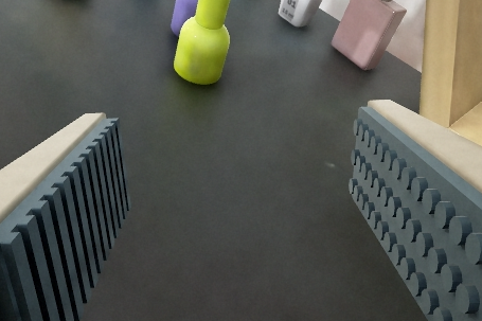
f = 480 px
Measured left/right from the fingertips, the pink square bottle near x=382, y=18 sits 10 centimeters to the right.
Measured left/right from the fingertips, the spot at pixel x=5, y=10 sits 14 centimeters to the left.
Measured left/right from the fingertips, the spot at pixel x=382, y=14 sits 10 centimeters to the right.
Measured left/right from the fingertips, the spot at pixel x=182, y=192 sits 2 centimeters to the left.
The approach depth from the fingertips to the pink square bottle near x=382, y=18 is about 26 centimeters.
Along where the gripper points, the separation between its tips and the lime bottle near x=208, y=51 is 19 centimeters.
